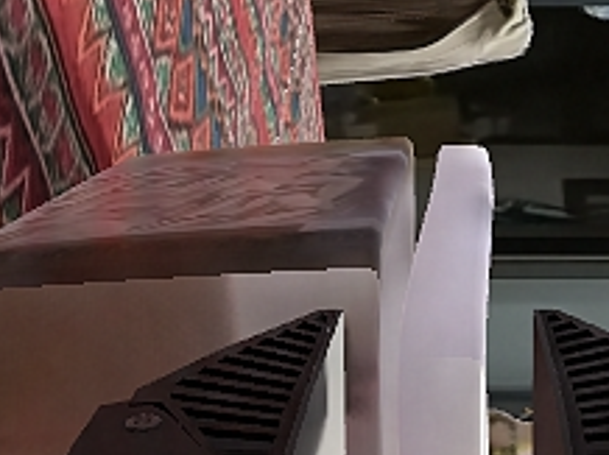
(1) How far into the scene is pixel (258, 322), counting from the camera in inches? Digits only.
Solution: 9.3
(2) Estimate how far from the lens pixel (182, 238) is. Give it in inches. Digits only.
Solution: 9.8
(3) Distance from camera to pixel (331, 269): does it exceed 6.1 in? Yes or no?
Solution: yes
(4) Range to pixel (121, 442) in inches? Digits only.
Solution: 6.0
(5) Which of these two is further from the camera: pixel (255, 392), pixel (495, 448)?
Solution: pixel (495, 448)
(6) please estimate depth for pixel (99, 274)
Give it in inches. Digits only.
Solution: 9.6
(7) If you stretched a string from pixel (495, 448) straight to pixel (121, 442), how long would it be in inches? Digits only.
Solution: 35.5
